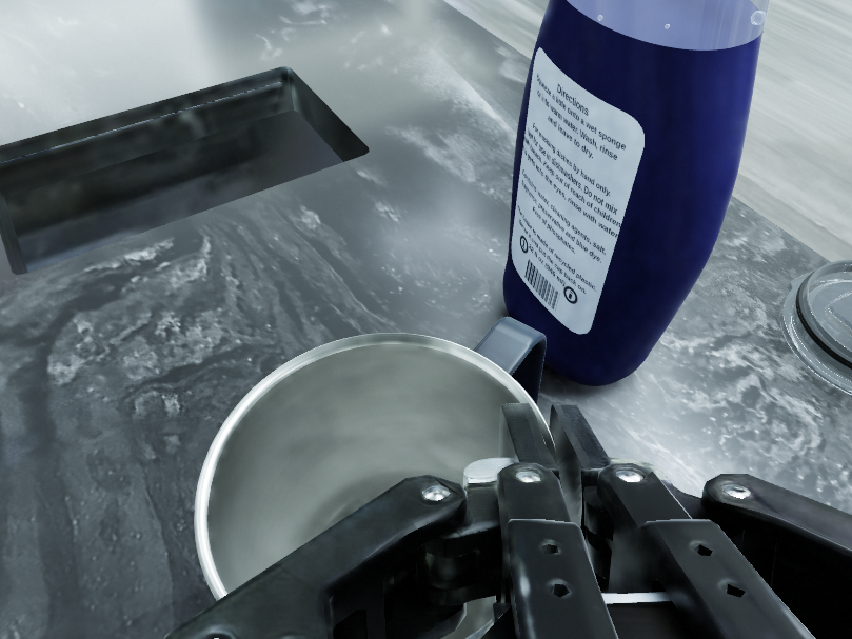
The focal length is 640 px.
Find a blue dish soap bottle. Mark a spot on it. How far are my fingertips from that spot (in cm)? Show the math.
Where the fingertips would meet: at (537, 438), depth ~ 17.0 cm
Blue dish soap bottle: at (640, 195), depth ~ 22.6 cm
Forward = object depth - fingertip depth = 22.6 - 17.0 = 5.6 cm
Right of the fingertips ~ 4.6 cm
Down from the fingertips ~ -7.7 cm
Straight-line distance = sqrt(forward**2 + right**2 + down**2) = sqrt(5.6**2 + 4.6**2 + (-7.7)**2) = 10.6 cm
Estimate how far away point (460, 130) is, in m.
0.47
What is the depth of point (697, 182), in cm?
21.5
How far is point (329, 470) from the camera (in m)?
0.22
